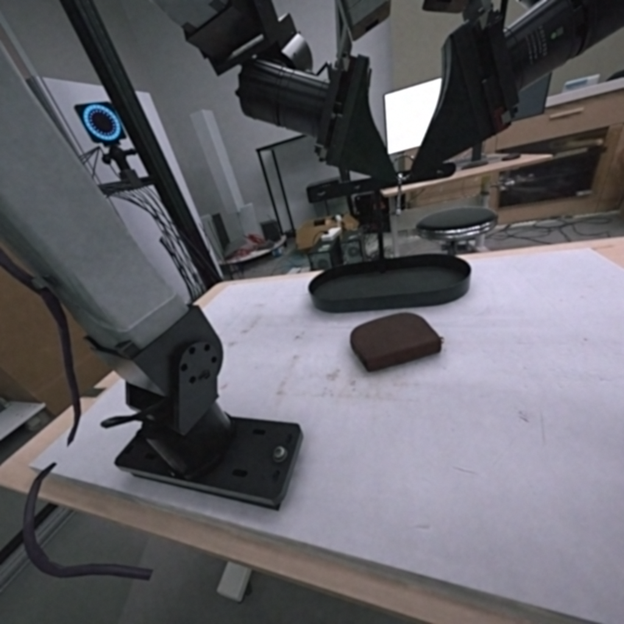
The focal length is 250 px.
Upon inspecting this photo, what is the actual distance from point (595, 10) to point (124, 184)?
4.670 ft

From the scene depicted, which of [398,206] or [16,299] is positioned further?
[16,299]

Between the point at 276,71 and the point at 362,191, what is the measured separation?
0.22 m

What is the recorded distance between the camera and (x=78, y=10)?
94.7cm

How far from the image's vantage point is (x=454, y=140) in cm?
28.0

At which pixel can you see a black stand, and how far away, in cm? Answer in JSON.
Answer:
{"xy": [428, 283], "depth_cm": 47.6}

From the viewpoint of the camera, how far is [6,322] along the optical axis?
4.183 ft

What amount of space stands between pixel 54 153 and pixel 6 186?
3.0 centimetres

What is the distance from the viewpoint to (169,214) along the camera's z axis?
130.6 centimetres

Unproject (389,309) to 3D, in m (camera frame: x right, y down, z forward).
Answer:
(0.133, -0.004, 0.439)

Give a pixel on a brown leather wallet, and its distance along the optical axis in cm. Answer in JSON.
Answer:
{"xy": [395, 331], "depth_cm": 34.8}

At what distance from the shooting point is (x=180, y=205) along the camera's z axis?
1317 mm

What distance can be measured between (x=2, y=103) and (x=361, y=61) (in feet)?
0.92

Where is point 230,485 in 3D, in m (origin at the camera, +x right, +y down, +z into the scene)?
(-0.071, 0.151, 0.221)

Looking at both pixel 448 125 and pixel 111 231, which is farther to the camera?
pixel 448 125

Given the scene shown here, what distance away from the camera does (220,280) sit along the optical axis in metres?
1.49

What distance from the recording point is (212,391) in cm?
21.9

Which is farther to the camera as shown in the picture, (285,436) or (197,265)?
(197,265)

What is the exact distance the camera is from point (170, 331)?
0.627 feet
